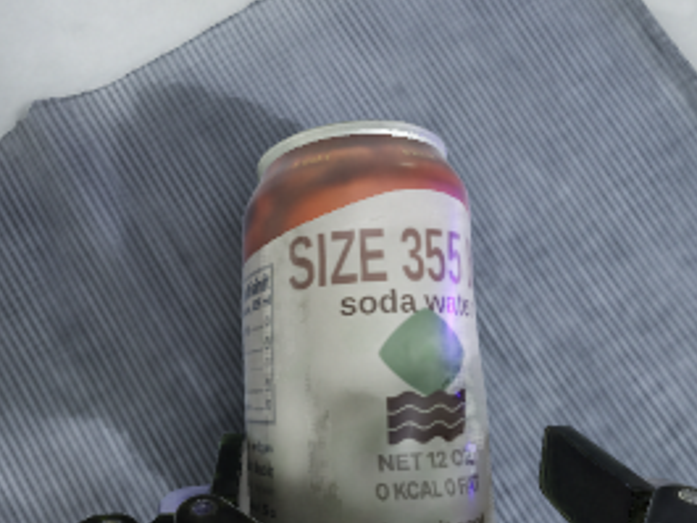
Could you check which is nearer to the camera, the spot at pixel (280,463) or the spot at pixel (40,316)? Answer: the spot at pixel (280,463)
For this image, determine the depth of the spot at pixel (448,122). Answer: 21.0 centimeters
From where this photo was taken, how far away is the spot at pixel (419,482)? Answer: 11.3 centimeters
